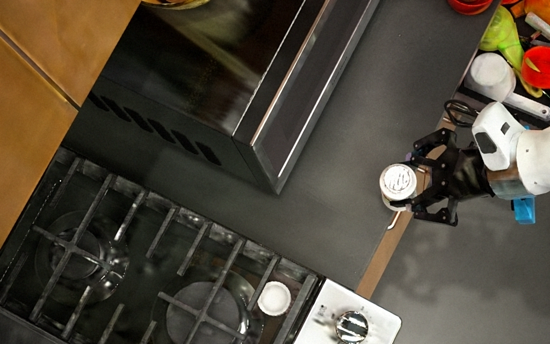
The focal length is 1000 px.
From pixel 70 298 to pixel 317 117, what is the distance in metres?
0.48

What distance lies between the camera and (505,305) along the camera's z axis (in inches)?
92.28

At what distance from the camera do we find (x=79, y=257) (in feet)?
5.03

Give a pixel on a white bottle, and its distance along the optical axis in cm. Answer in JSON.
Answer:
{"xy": [395, 178], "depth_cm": 142.6}

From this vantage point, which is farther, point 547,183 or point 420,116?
point 420,116

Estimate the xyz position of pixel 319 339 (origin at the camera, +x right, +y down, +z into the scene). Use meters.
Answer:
(0.066, 0.246, 1.463)

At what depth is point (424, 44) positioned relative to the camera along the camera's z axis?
5.337ft

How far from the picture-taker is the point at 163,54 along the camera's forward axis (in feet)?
4.40

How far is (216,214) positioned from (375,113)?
30.3 centimetres

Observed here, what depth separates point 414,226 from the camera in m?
2.42

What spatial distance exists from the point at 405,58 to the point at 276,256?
0.40m

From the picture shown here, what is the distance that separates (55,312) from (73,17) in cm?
67.3

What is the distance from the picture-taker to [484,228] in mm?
2393

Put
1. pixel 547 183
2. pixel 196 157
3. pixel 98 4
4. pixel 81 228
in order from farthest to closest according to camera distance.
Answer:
pixel 196 157, pixel 81 228, pixel 547 183, pixel 98 4

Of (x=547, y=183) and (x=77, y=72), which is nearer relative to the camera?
(x=77, y=72)

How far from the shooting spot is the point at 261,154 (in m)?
1.35

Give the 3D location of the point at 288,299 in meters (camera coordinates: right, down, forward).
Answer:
(0.021, 0.192, 1.504)

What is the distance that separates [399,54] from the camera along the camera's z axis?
1.63 m

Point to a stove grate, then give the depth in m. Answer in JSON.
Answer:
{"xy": [83, 165], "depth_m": 1.554}
